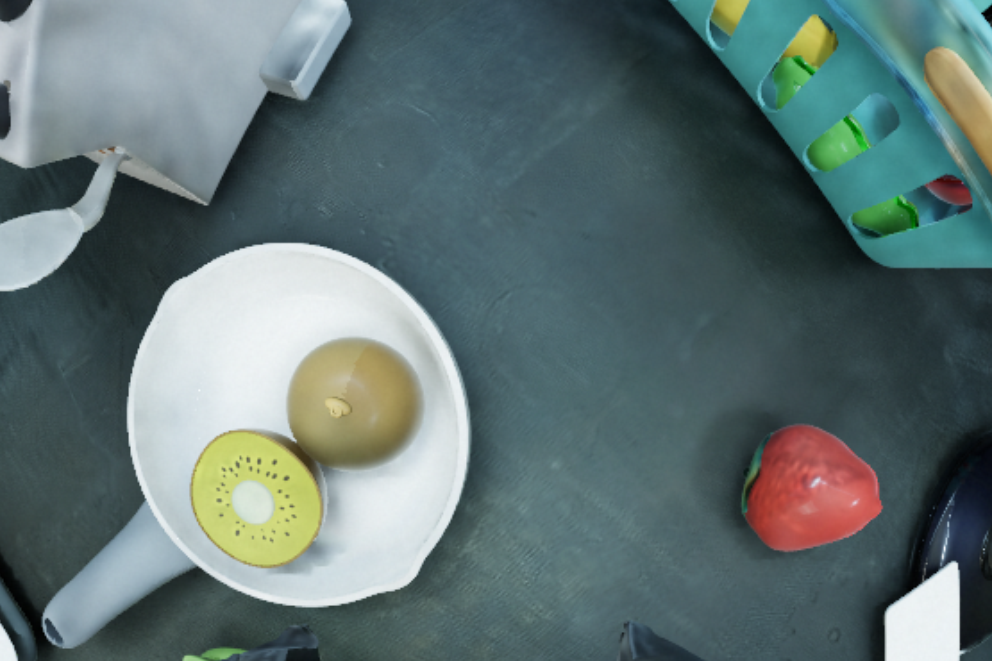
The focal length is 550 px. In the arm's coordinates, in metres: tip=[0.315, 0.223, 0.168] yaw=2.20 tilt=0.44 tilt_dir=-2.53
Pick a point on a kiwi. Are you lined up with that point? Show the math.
Kiwi: pixel (236, 495)
Spot straight below the gripper: (473, 514)
Gap right in the picture ~ -0.075 m
Gap up in the picture ~ 0.010 m
Picture right, in the arm's axes = (cos(yaw), sin(yaw)) = (cos(2.20), sin(2.20)) = (-0.589, 0.808)
Picture up, in the arm's axes = (-sin(yaw), cos(yaw)) = (-0.808, -0.589)
Move = gap right * picture right + gap up * picture up = -0.075 * (-0.589, 0.808) + 0.010 * (-0.808, -0.589) = (0.036, -0.066) m
Target = tip + move = (0.315, 0.223) + (0.036, -0.066) = (0.351, 0.157) m
Length of the move = sqrt(0.036**2 + (-0.066)**2) = 0.075 m
Lined up (within 0.02 m)? 0.075 >= 0.02, so no
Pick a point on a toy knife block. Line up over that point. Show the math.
Toy knife block: pixel (217, 41)
Spot straight below the gripper: (473, 514)
Gap right in the picture ~ -0.086 m
Gap up in the picture ~ 0.158 m
Picture right, in the arm's axes = (cos(yaw), sin(yaw)) = (cos(2.20), sin(2.20)) = (-0.589, 0.808)
Picture up, in the arm's axes = (-sin(yaw), cos(yaw)) = (-0.808, -0.589)
Move = gap right * picture right + gap up * picture up = -0.086 * (-0.589, 0.808) + 0.158 * (-0.808, -0.589) = (-0.077, -0.163) m
Target = tip + move = (0.315, 0.223) + (-0.077, -0.163) = (0.238, 0.060) m
Length of the move = sqrt((-0.077)**2 + (-0.163)**2) = 0.180 m
Lined up already (within 0.02 m)? 0.180 >= 0.02, so no
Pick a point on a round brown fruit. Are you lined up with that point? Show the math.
Round brown fruit: pixel (338, 384)
Spot straight below the gripper: (473, 514)
Gap right in the picture ~ -0.039 m
Gap up in the picture ~ 0.047 m
Picture right, in the arm's axes = (cos(yaw), sin(yaw)) = (cos(2.20), sin(2.20)) = (-0.589, 0.808)
Picture up, in the arm's axes = (-sin(yaw), cos(yaw)) = (-0.808, -0.589)
Move = gap right * picture right + gap up * picture up = -0.039 * (-0.589, 0.808) + 0.047 * (-0.808, -0.589) = (-0.015, -0.059) m
Target = tip + move = (0.315, 0.223) + (-0.015, -0.059) = (0.300, 0.164) m
Length of the move = sqrt((-0.015)**2 + (-0.059)**2) = 0.061 m
Lined up (within 0.02 m)? 0.061 >= 0.02, so no
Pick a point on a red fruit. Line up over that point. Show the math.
Red fruit: pixel (830, 504)
Spot straight below the gripper: (473, 514)
Gap right in the picture ~ 0.112 m
Gap up in the picture ~ 0.005 m
Picture right, in the arm's axes = (cos(yaw), sin(yaw)) = (cos(2.20), sin(2.20)) = (-0.589, 0.808)
Picture up, in the arm's axes = (-sin(yaw), cos(yaw)) = (-0.808, -0.589)
Move = gap right * picture right + gap up * picture up = 0.112 * (-0.589, 0.808) + 0.005 * (-0.808, -0.589) = (-0.070, 0.088) m
Target = tip + move = (0.315, 0.223) + (-0.070, 0.088) = (0.245, 0.311) m
Length of the move = sqrt((-0.070)**2 + 0.088**2) = 0.112 m
Lined up already (within 0.02 m)? 0.112 >= 0.02, so no
